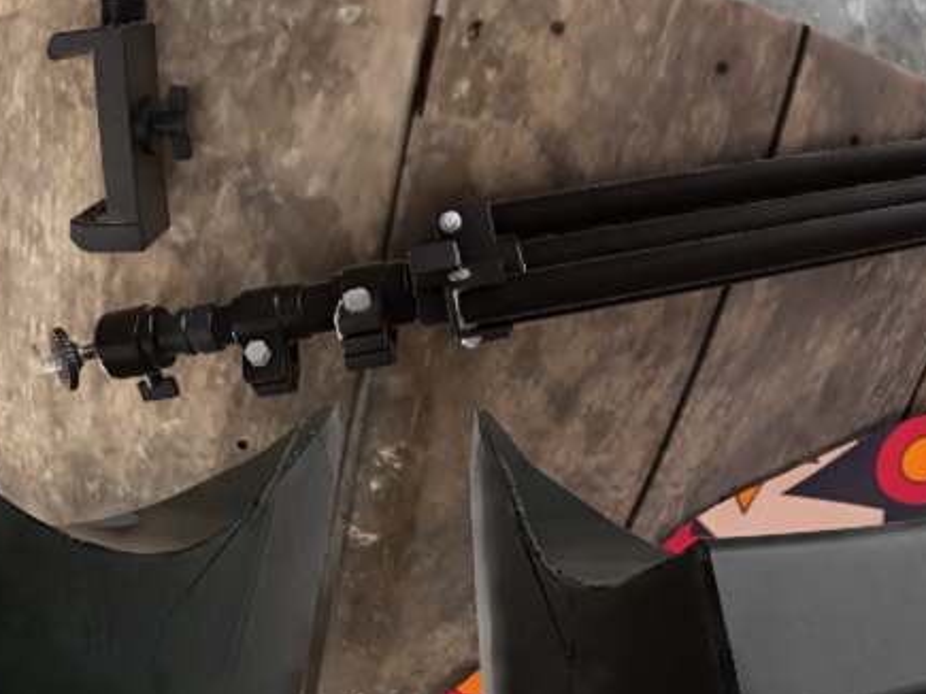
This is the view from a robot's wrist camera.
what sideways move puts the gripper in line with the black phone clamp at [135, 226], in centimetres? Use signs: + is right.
-10.8
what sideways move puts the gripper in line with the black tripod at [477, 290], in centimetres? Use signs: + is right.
+1.7
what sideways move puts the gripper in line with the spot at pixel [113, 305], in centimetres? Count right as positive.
-14.1
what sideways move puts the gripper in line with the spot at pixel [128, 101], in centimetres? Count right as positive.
-10.5
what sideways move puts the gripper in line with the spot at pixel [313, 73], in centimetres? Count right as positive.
-4.5
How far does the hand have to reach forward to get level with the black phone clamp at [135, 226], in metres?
0.098
